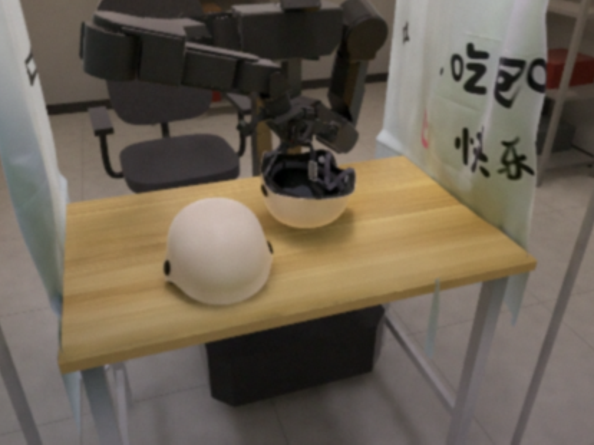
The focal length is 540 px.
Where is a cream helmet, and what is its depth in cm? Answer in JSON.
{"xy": [208, 254], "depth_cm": 104.6}
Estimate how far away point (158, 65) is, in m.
1.011
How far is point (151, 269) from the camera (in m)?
1.179
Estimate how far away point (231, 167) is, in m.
2.227
